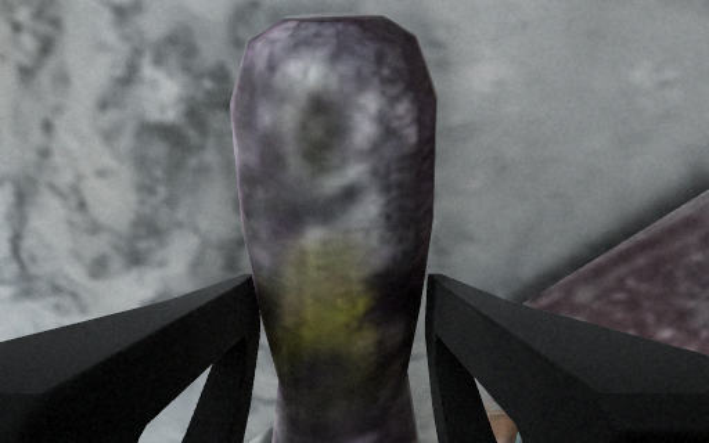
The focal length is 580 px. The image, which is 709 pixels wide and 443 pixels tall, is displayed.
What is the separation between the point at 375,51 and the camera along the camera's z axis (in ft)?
0.277

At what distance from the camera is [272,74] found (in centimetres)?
8.5

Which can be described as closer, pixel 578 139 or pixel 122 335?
pixel 122 335

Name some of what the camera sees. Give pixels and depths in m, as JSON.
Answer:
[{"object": "purple handled scraper", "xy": [333, 176], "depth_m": 0.090}]

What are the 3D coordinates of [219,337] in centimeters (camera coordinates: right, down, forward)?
(-2.1, 1.8, 8.8)

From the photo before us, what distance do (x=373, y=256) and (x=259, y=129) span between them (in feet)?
0.094

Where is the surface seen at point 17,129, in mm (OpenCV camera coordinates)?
(-82, -22, 140)

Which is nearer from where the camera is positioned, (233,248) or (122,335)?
(122,335)

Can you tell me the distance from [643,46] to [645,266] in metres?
0.055

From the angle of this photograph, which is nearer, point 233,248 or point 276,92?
point 276,92

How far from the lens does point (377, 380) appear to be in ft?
0.374

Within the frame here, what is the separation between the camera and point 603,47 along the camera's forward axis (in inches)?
5.14

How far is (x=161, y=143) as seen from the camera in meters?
0.141

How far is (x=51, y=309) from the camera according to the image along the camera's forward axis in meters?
0.165

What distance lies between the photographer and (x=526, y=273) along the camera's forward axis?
0.159 m

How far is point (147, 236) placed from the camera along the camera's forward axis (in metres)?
0.154

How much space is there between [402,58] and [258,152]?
1.04 inches

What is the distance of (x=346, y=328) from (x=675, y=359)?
0.061 meters
